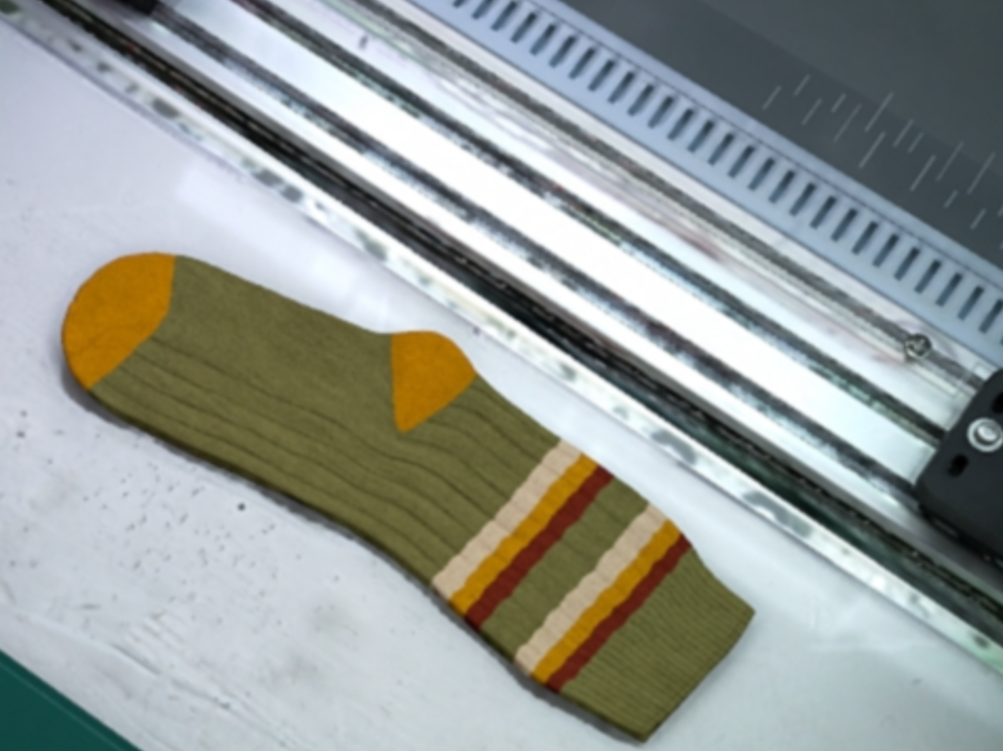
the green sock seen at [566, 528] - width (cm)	9.1
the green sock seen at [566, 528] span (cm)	32.5
